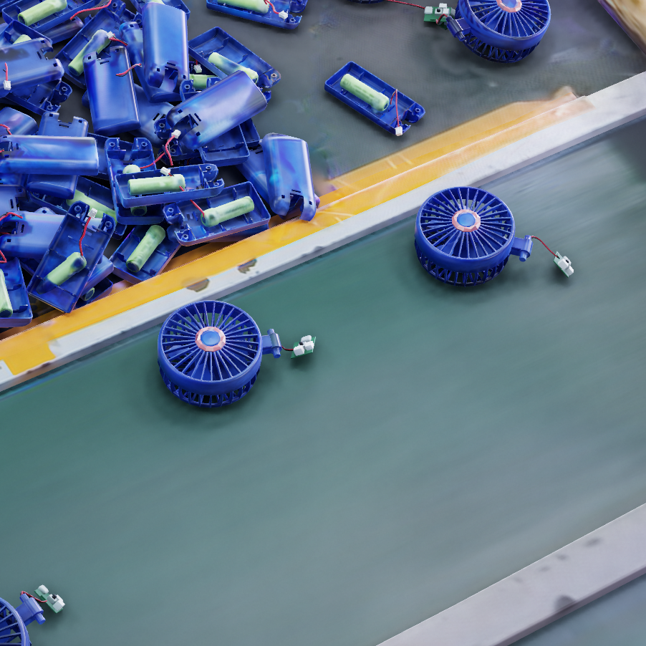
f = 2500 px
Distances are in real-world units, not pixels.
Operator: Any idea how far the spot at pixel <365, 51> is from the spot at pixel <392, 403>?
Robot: 0.41 m.
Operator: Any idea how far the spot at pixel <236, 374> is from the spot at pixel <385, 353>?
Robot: 0.15 m.
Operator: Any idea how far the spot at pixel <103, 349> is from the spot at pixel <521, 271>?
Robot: 0.38 m.
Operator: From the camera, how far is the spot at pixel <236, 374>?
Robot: 2.06 m.
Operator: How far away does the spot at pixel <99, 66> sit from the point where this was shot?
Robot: 2.27 m.
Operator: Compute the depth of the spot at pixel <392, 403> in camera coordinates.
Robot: 2.11 m.
